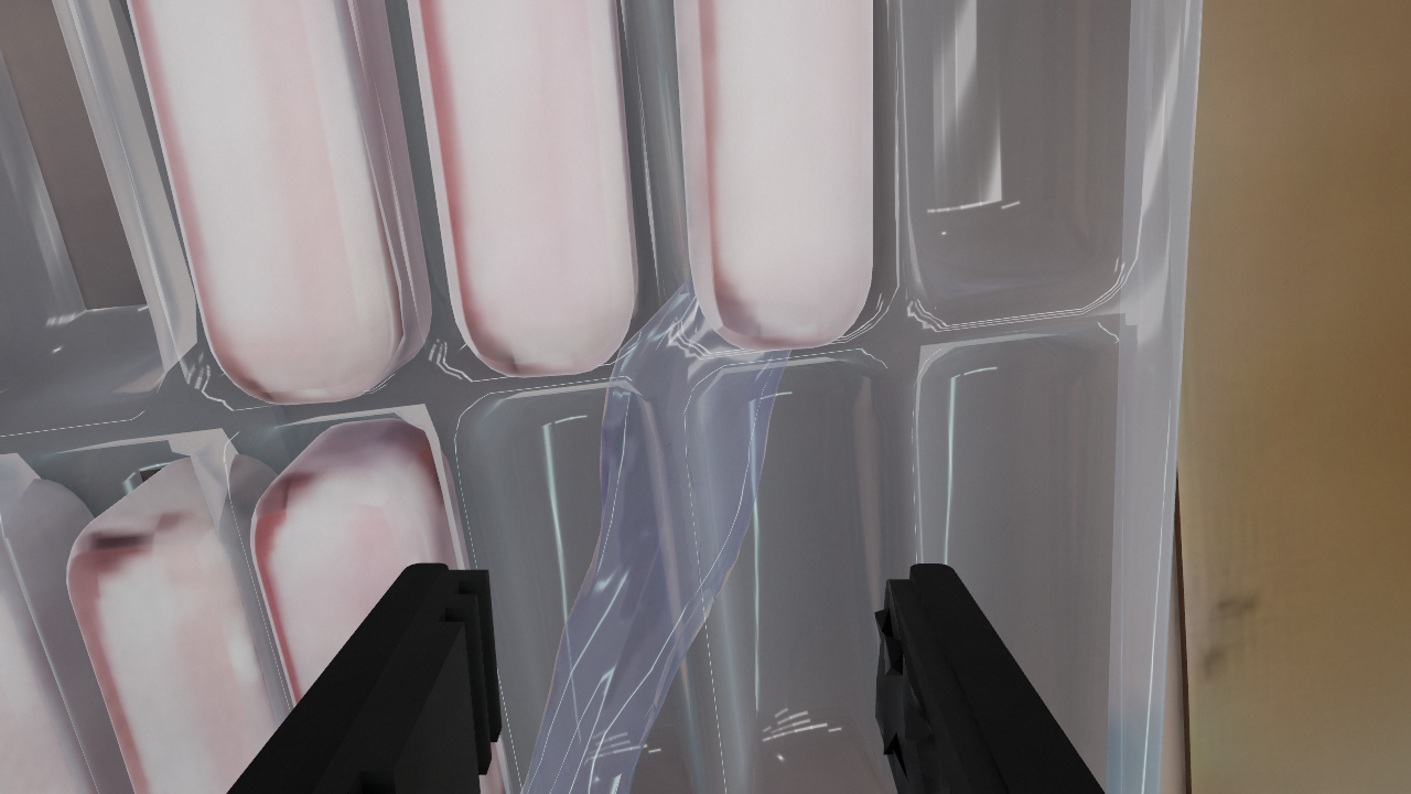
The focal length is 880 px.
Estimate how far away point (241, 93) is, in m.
0.129
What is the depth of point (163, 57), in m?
0.128
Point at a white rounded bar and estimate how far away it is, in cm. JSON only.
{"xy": [503, 165], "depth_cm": 13.4}
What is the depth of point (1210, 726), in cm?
21.2
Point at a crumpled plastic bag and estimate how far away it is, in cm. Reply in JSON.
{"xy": [593, 744], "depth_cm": 17.1}
